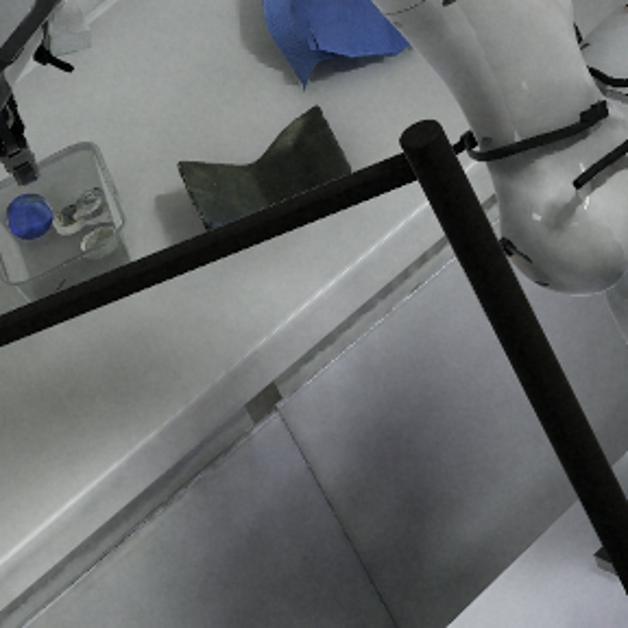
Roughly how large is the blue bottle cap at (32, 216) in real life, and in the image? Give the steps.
Real size ~ 3.9 cm
Edges: (7, 216), (51, 216)
Size in the image = 51 - 7 = 44 px
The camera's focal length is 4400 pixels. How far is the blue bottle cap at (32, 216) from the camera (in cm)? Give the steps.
Depth = focal length * real size / size in the image = 4400 * 3.9 / 44 = 390.0 cm
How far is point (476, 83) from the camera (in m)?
3.087
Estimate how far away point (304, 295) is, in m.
3.553
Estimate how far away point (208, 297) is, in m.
3.613
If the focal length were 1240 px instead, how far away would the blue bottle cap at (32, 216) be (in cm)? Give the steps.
Depth = focal length * real size / size in the image = 1240 * 3.9 / 44 = 109.9 cm
